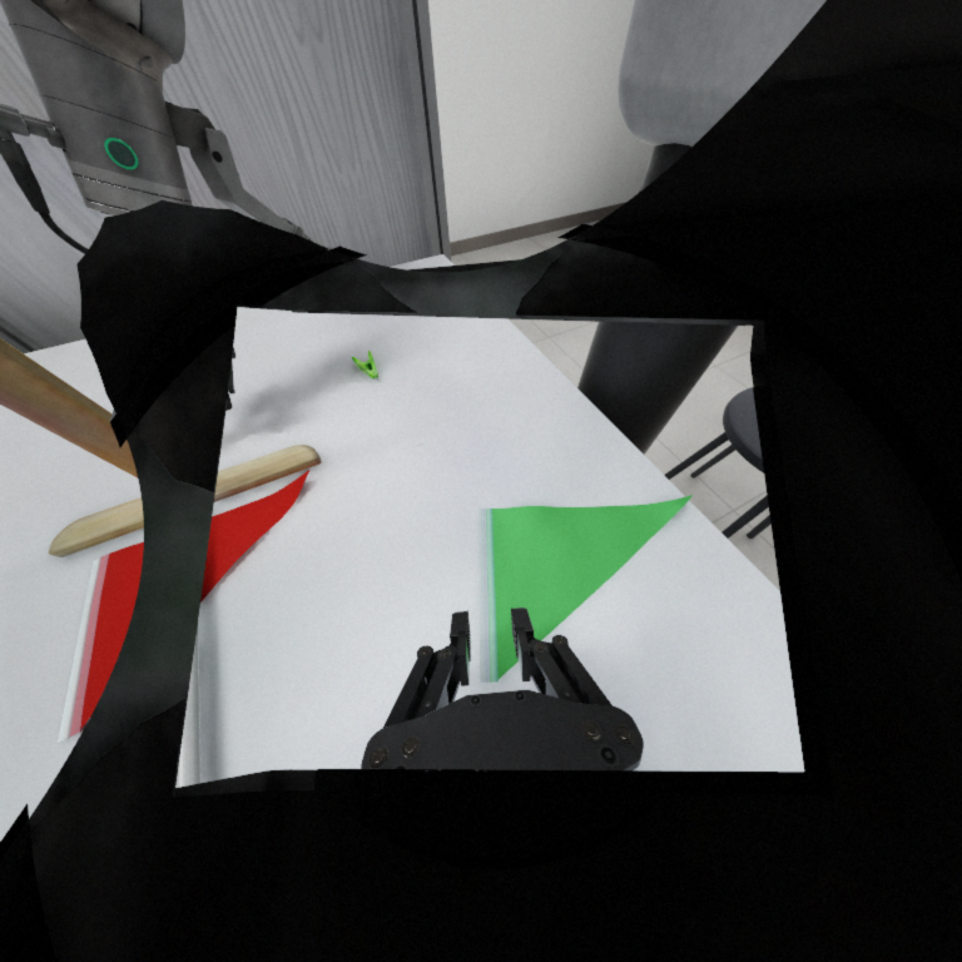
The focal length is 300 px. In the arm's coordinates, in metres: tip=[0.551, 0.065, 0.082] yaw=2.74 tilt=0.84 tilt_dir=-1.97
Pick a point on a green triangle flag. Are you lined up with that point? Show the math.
Green triangle flag: pixel (540, 541)
Where the gripper would land, going straight down: (489, 630)
Gap right in the image ≈ 0.050 m
Gap up in the image ≈ 0.067 m
Image right, in the arm's axes = (cos(yaw), sin(yaw)) = (cos(2.74), sin(2.74)) = (-0.920, 0.391)
Image up, in the arm's axes = (-sin(yaw), cos(yaw)) = (-0.391, -0.920)
Move = gap right × image right + gap up × image up = 0.050 × (-0.920, 0.391) + 0.067 × (-0.391, -0.920) = (-0.072, -0.042) m
Goal = tip + move = (0.551, 0.065) + (-0.072, -0.042) = (0.479, 0.023) m
Distance to move = √((-0.072)² + (-0.042)²) = 0.083 m
Lined up (within 0.02 m)? 0.083 ≥ 0.02, so no
